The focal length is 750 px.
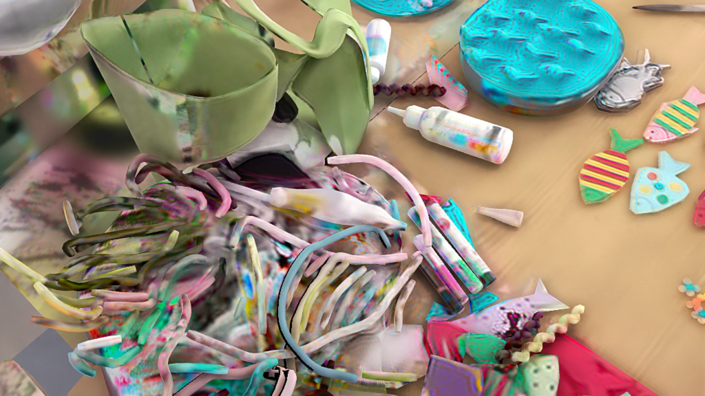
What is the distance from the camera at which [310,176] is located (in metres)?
0.64

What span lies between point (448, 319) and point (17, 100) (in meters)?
0.40

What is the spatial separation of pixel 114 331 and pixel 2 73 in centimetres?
24.8

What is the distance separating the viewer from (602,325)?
541mm

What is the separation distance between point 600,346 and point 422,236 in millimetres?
155

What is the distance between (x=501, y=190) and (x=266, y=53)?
226 millimetres

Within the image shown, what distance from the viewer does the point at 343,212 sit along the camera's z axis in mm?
590

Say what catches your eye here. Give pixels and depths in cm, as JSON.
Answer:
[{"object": "grey fish", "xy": [622, 88], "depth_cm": 66.8}, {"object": "light blue fish", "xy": [644, 196], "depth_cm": 60.0}, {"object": "striped pink fish cutout", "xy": [679, 113], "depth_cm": 64.6}]

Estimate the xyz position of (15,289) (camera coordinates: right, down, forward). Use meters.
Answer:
(-0.610, 0.166, 1.355)

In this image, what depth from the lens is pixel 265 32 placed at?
0.62m

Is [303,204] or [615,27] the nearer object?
[303,204]

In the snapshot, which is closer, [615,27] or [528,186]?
[528,186]

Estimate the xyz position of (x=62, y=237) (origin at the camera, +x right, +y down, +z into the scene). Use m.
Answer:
(-0.252, 0.034, 0.650)

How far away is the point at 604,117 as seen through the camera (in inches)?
25.90

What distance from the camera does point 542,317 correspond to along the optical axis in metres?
0.55

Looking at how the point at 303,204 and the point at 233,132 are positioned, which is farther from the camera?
the point at 303,204

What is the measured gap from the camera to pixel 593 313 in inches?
21.57

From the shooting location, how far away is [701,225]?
22.73 inches
